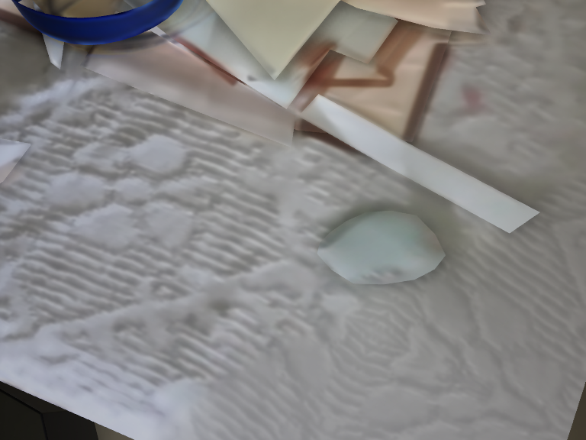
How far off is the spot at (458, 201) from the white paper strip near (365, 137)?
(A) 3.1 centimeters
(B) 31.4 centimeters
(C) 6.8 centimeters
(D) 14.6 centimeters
C

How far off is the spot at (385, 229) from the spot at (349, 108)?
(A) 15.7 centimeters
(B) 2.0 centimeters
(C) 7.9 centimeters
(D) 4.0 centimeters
C

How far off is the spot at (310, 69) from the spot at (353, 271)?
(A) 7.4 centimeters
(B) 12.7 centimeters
B

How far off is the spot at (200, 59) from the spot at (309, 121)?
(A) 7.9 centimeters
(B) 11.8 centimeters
A

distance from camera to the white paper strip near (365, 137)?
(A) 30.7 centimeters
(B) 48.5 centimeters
B

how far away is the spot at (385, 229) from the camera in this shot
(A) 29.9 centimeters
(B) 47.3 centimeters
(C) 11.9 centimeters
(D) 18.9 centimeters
B

